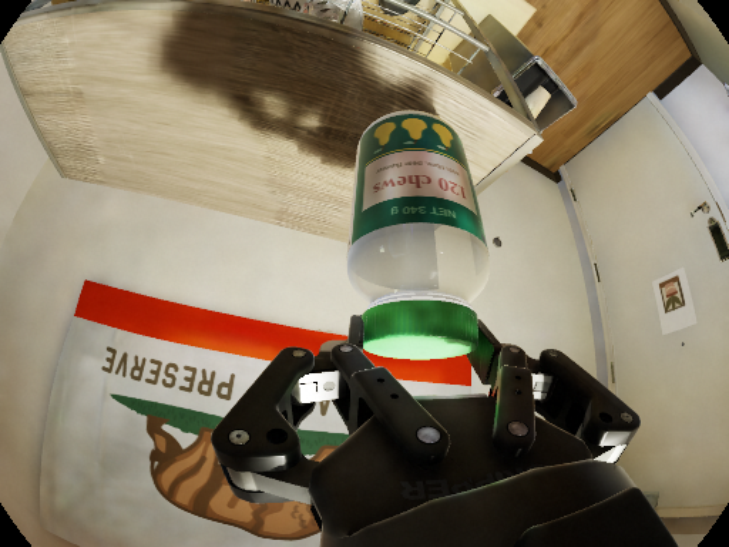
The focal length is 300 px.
- Let me know the depth of the surface at column 383, row 130. I need it in cm. Round it.
- Roughly 18 centimeters
- I need the actual distance from the green lidded clear jar at column 442, row 237 to the shoe rack at column 218, row 127, not the on-screen one. I need it in cm. Round it.
- Roughly 26 centimeters
- Is the separation between the surface at column 341, row 277 and the camera under 40 centimeters?
- No
- Is the surface at column 386, row 63 less than 30 centimeters from the camera?
- Yes
- Please estimate how far the surface at column 341, row 277 lies from the surface at column 358, row 452. I need it in cm. Round it.
- Roughly 92 centimeters
